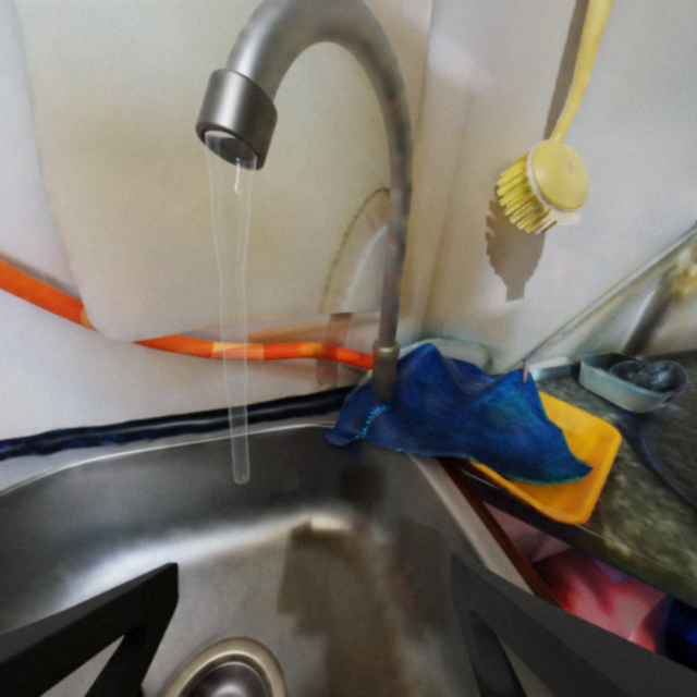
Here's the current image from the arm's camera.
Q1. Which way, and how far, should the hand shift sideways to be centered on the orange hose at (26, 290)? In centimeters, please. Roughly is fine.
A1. 21 centimeters left

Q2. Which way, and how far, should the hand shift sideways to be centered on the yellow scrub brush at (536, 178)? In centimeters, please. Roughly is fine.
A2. 17 centimeters right

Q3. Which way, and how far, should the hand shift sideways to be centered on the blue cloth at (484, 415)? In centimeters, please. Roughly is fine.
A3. 16 centimeters right

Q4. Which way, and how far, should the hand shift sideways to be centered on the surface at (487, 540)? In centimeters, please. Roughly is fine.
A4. 11 centimeters right

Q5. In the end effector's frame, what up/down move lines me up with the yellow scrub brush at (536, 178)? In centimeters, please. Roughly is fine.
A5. 21 centimeters up

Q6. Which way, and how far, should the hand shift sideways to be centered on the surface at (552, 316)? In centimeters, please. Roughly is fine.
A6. 29 centimeters right

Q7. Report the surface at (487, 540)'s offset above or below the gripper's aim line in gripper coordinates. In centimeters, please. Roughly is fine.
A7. 7 centimeters down

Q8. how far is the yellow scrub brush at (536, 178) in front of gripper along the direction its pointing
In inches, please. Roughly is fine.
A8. 6 inches

